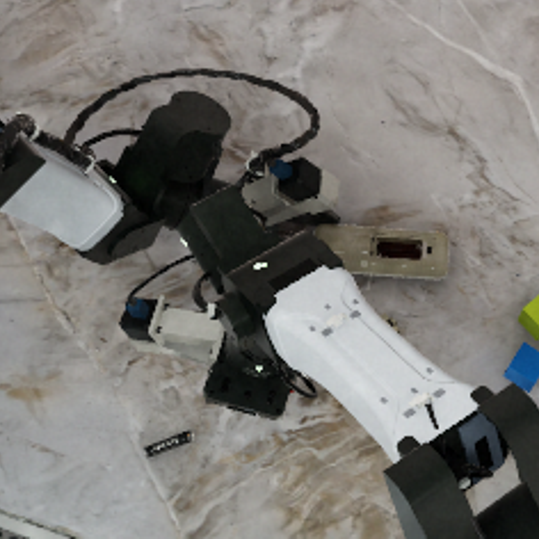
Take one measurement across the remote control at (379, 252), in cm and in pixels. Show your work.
Actual size ≈ 4.7 cm
Edges: (378, 276), (382, 228)
Size in the image = √((382 - 378)² + (276 - 228)²) = 48 px
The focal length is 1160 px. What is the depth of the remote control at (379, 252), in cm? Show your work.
Distance from the camera = focal length · actual size / size in the image = 1160 · 4.7 / 48 = 113.6 cm
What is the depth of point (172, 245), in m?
1.117
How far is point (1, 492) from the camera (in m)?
0.987
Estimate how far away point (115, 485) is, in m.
1.002
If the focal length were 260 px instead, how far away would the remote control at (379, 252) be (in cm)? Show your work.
Distance from the camera = focal length · actual size / size in the image = 260 · 4.7 / 48 = 25.5 cm
